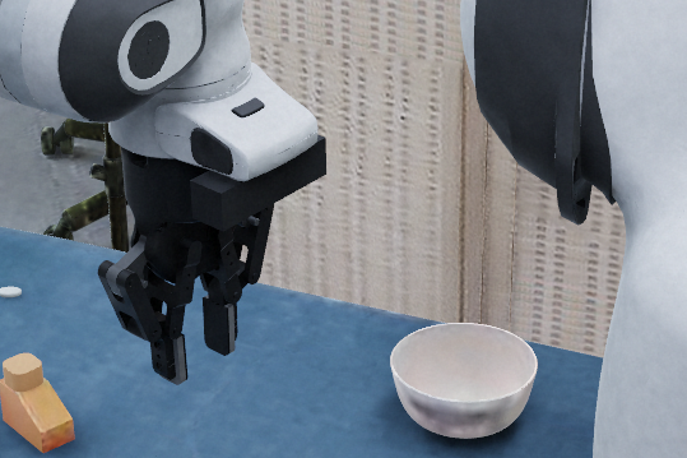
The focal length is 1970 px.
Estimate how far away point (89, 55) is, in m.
1.037
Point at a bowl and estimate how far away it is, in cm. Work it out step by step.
Position in the image: (453, 360)
Endpoints: (393, 380), (533, 380)
Span in the image = 533 − 393 = 140 px
Real span ≈ 11.0 cm
Depth = focal length × real span / span in the image = 1970 × 11.0 / 140 = 154.8 cm
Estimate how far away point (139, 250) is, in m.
1.207
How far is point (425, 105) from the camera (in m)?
2.345
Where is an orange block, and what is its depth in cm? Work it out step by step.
Position in the image: (31, 403)
Endpoints: (5, 359), (54, 448)
Span in the image = √((54 − 5)² + (448 − 359)²) = 102 px
Real span ≈ 8.2 cm
Depth = focal length × real span / span in the image = 1970 × 8.2 / 102 = 158.4 cm
